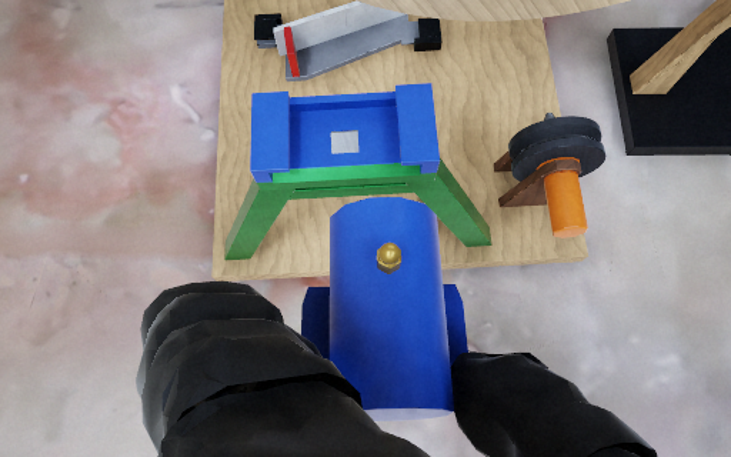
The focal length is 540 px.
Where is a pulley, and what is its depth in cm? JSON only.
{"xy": [538, 146], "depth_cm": 22.6}
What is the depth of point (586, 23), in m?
0.320
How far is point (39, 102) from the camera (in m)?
0.311
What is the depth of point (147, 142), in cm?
30.0
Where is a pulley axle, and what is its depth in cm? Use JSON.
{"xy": [574, 216], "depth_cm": 22.4}
